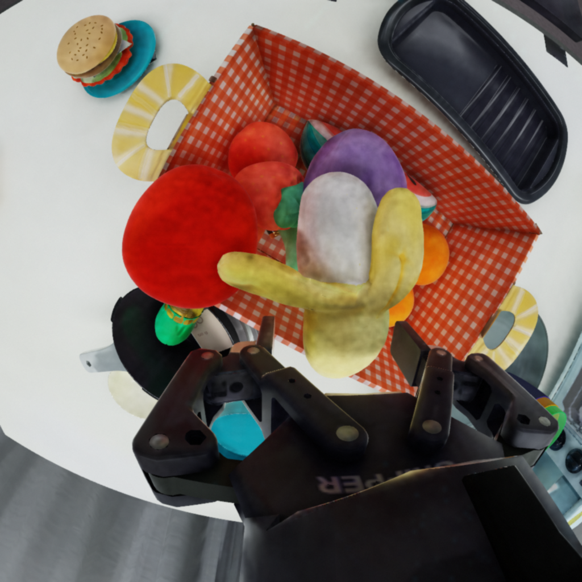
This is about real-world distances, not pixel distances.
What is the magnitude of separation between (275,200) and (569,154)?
0.410 metres

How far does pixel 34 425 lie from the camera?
378 mm

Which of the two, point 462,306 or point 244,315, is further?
point 462,306

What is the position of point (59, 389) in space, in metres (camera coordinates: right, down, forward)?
(-0.369, 0.157, 0.340)

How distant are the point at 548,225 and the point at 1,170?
740 mm

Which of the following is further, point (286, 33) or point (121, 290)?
point (121, 290)

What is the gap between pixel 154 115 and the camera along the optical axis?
141mm

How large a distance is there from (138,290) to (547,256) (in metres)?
0.468

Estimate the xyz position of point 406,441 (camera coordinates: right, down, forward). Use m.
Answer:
(0.034, 0.044, 0.072)

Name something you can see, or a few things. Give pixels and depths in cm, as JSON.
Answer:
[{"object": "black tray", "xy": [513, 142], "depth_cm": 23.0}, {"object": "toy burger", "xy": [102, 50], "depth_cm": 15.9}, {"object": "plush banana", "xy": [366, 272], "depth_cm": 12.3}, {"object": "red plush toy", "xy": [192, 227], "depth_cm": 12.4}]

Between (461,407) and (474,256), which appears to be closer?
(461,407)

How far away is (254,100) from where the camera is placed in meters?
0.195

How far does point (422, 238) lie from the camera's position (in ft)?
0.386

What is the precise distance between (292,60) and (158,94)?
0.090 metres

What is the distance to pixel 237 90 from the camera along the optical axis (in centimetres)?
16.7

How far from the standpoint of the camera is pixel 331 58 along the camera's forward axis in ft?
0.453

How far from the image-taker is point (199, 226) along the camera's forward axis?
12.5cm

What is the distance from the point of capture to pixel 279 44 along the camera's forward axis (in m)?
0.139
